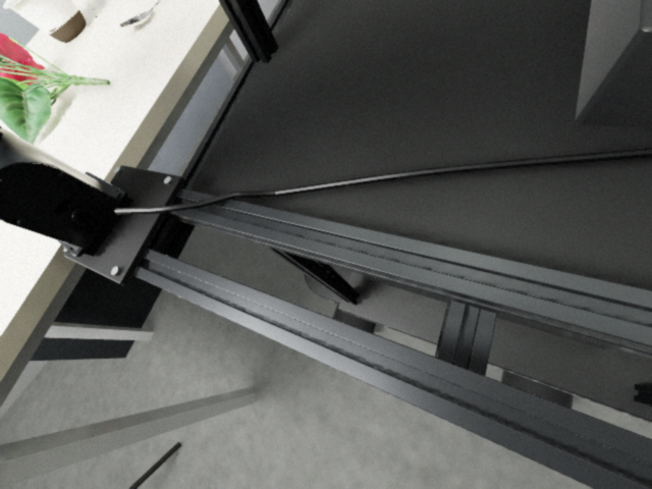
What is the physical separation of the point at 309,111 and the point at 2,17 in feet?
4.216

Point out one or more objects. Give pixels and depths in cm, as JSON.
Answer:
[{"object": "artificial anthurium plant", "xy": [22, 118], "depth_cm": 43.9}]

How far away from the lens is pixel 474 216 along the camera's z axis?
20.4 cm

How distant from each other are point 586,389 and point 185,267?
726mm

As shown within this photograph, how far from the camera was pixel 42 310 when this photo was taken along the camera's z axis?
0.324m

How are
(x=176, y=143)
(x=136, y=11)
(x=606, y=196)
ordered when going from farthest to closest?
(x=176, y=143)
(x=136, y=11)
(x=606, y=196)

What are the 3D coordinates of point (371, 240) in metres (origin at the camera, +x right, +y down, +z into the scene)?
(0.034, -0.003, 0.197)

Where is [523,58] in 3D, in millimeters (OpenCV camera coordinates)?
(182, -172, 241)

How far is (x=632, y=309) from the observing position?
0.142m

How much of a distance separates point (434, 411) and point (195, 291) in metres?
0.202

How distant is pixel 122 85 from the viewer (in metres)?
0.432

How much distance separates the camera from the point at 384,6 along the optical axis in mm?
330

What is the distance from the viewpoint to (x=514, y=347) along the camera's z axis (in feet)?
1.824

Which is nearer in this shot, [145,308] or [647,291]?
[647,291]

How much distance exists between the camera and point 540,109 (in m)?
0.219

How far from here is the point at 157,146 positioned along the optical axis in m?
0.449

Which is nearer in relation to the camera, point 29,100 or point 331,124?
point 331,124

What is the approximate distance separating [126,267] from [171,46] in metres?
0.392
